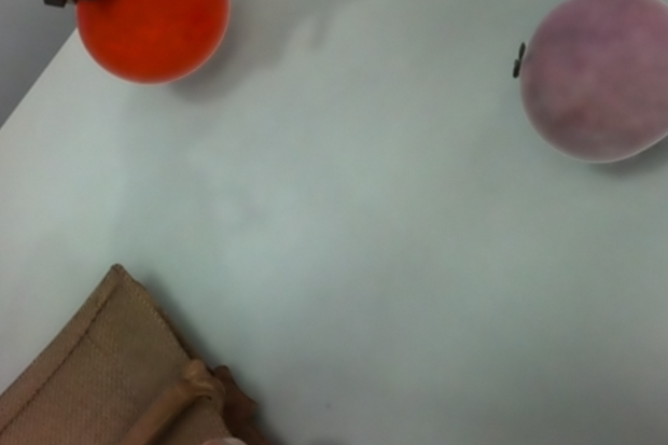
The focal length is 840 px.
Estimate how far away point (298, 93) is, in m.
0.446
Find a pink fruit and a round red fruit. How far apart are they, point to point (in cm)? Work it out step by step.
Pink fruit: at (624, 59), depth ≈ 28.6 cm
Round red fruit: at (158, 11), depth ≈ 41.9 cm
Offset in the image plane ≈ 19.8 cm
Depth offset = 41.9 − 28.6 = 13.3 cm
Distance = √(offset in the image plane² + depth offset²) = √(19.8² + 13.3²) = 23.9 cm
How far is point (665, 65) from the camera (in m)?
0.289
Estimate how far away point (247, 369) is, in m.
0.389
